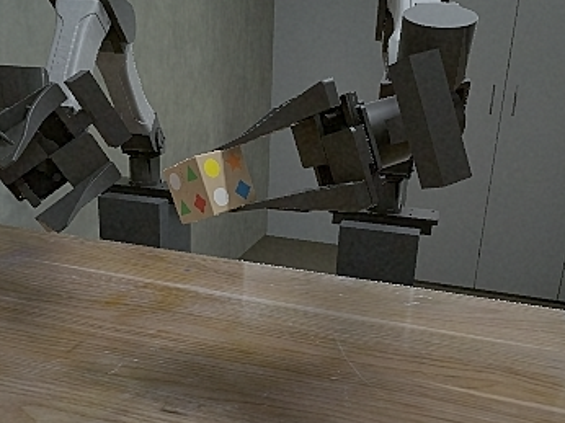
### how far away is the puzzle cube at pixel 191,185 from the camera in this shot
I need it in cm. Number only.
41.9

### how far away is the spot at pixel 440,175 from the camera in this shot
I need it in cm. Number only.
34.7

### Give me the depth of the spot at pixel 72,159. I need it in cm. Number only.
55.6

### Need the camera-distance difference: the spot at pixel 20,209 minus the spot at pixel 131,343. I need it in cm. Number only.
90.8

